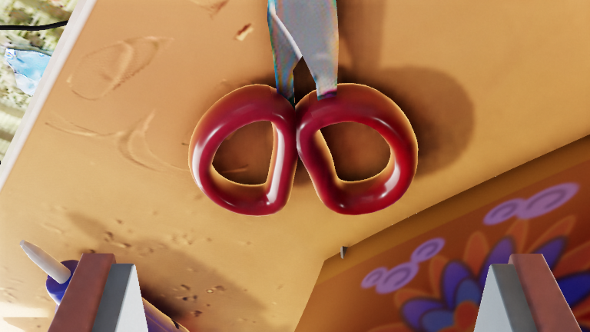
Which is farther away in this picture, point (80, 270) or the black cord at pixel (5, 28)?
The black cord at pixel (5, 28)
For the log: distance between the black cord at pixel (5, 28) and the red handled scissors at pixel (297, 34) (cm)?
About 43.2 cm
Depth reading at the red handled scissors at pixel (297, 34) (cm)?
About 17.2 cm
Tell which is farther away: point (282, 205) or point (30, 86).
Point (30, 86)
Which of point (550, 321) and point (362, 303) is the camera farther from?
Point (362, 303)
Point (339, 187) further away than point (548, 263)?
Yes
